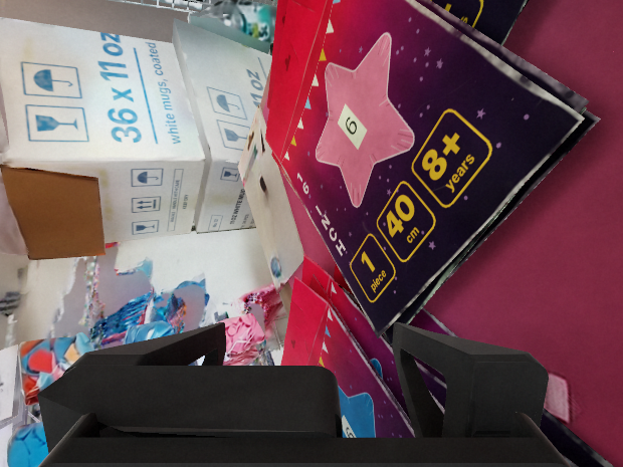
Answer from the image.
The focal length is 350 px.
I want to know how far the carton near (x=68, y=169) is from the balloon packet near (x=353, y=107). No need to be exact. Answer: Around 56 cm.
Find which of the balloon packet near (x=353, y=107) and the carton near (x=68, y=169) lies farther from the camera. Answer: The carton is the more distant one.
What's the range from the camera to the spot at pixel (x=79, y=57)? No need to be exact. Answer: 67 cm from the camera.
When you look at this picture and think about how far things are from the camera, which would you say is nearer, the spot at pixel (x=436, y=349) or the spot at pixel (x=211, y=95)? Answer: The spot at pixel (x=436, y=349), I think.
Need depth of the spot at pixel (x=122, y=228) from the camera. No need to be exact. Answer: Approximately 77 cm.
